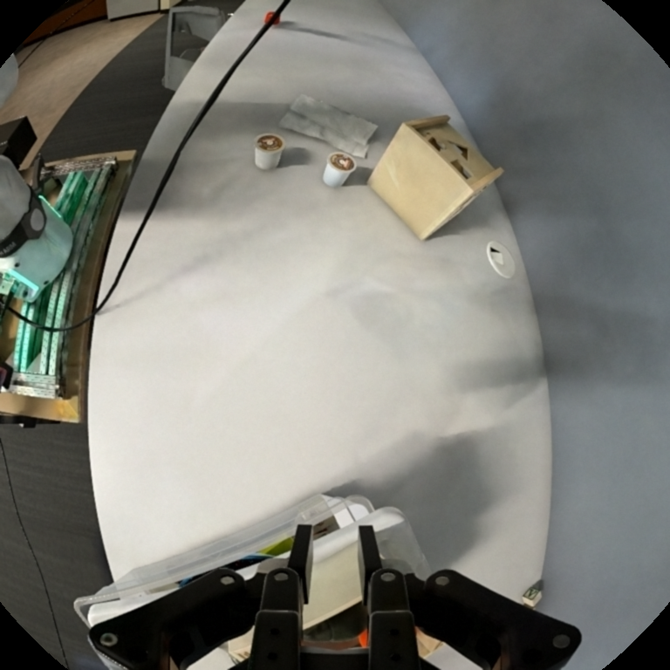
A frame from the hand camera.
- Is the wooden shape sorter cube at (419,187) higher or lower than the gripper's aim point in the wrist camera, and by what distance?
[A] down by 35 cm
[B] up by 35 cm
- B
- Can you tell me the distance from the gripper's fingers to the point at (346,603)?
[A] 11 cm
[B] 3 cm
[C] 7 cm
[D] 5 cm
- C
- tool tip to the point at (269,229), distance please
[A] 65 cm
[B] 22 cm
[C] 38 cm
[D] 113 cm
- C
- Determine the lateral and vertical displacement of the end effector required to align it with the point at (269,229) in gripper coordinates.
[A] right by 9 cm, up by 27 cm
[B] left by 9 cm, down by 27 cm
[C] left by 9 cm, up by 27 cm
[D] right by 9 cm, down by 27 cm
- C
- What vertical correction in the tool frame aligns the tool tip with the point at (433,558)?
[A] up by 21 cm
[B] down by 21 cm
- B
